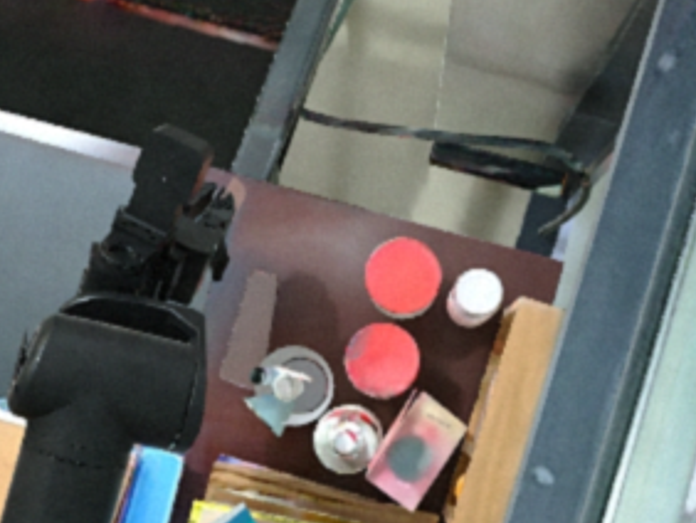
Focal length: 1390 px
What depth would a depth sensor at the camera report for point x=406, y=164 in feet? Return JSON.
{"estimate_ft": 7.2}
Is point x=159, y=502 more distant from the camera than 2 feet? Return JSON.
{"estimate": true}
Which has the larger depth value, point x=529, y=294 or point x=576, y=144? Return JSON.
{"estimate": "point x=576, y=144"}
So how far away from us is point x=497, y=423 in this picture in feet? Return JSON.
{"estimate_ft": 4.0}
